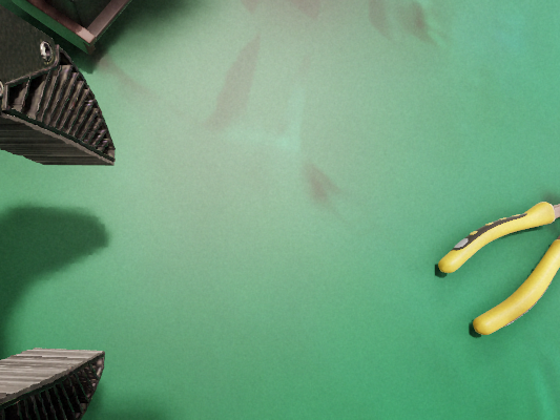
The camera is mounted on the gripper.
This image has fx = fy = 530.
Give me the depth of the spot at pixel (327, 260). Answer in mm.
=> About 293 mm.
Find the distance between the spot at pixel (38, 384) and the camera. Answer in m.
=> About 0.142 m.
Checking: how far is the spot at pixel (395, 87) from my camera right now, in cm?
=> About 31.0 cm.
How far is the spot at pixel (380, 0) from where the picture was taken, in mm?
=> About 312 mm.
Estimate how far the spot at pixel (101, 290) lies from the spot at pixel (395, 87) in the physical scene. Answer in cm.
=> About 19.8 cm.
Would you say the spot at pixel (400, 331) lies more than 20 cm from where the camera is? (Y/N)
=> Y.
